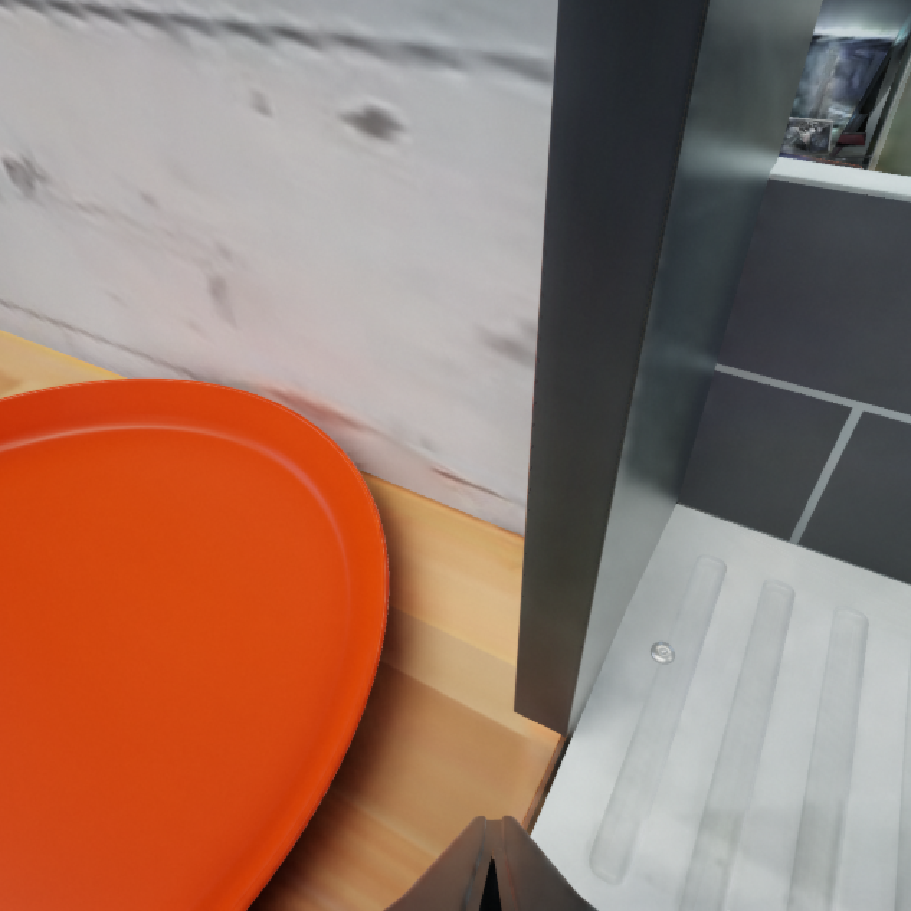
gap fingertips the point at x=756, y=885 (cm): 7.0
